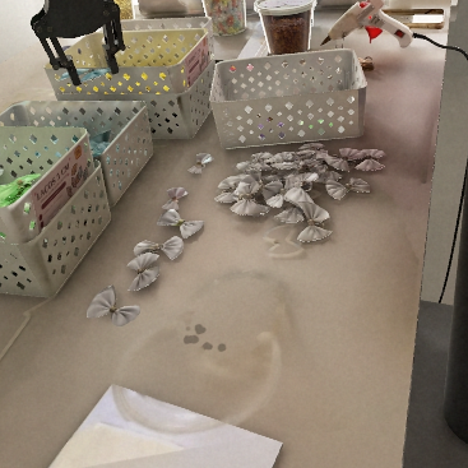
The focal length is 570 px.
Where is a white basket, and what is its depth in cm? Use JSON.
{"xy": [286, 111], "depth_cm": 65.1}
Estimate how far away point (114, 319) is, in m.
0.46
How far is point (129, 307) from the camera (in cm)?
47.1
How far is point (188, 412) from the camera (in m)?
0.38
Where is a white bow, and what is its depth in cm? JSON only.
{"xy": [193, 227], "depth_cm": 54.9}
